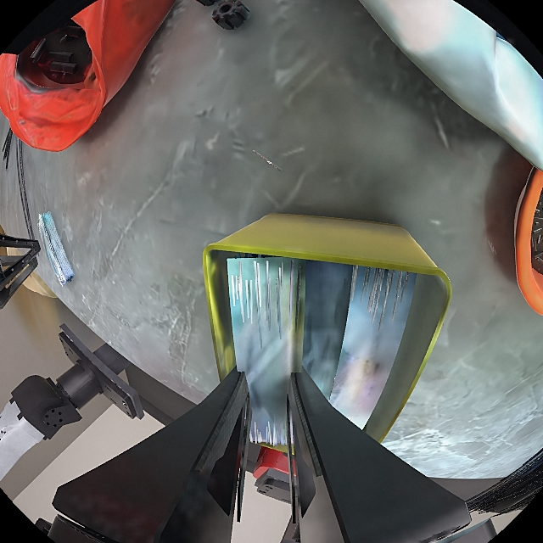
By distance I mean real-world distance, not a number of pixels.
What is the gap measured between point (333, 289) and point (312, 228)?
2.6cm

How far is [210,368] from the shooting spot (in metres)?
0.188

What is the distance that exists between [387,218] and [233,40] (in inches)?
5.26

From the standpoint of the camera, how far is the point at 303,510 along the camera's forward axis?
0.161 ft

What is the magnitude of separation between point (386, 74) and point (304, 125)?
5.1cm

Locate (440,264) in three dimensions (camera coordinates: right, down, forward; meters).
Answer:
(0.087, -0.004, 0.101)

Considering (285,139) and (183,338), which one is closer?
(285,139)

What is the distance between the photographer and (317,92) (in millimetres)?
92

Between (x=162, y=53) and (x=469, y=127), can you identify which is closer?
(x=469, y=127)

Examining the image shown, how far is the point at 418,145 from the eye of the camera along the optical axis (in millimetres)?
86

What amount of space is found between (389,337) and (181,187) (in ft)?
0.451

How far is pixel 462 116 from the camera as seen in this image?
2.79 inches

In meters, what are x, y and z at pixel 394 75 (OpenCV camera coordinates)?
(0.059, -0.094, 0.076)

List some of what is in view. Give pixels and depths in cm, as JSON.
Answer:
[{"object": "dark grey ribbed cylinder", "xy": [237, 11], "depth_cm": 7.2}]

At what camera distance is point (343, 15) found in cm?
6.8

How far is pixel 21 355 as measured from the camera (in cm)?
83.5

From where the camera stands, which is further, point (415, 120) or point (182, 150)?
point (182, 150)

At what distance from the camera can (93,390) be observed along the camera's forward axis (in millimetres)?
272
